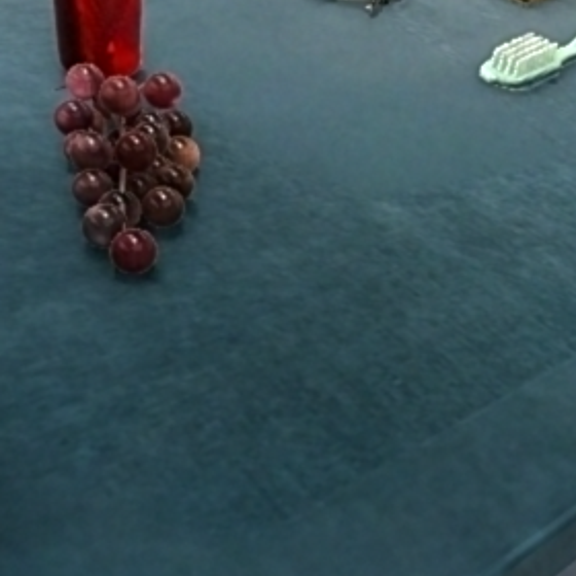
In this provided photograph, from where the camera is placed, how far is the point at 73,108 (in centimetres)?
47.3

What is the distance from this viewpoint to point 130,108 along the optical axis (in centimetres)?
45.4

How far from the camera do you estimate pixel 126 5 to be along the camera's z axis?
0.534 m

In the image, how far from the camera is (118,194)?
0.423 m

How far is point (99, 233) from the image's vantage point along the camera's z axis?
1.341ft

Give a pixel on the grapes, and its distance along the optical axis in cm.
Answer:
(151,188), 43.6 cm

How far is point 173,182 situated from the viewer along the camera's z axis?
44.1 cm

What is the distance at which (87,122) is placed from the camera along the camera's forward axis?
47.6 cm

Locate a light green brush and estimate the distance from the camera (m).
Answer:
(533, 64), 0.623 m

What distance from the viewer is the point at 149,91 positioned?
1.617ft
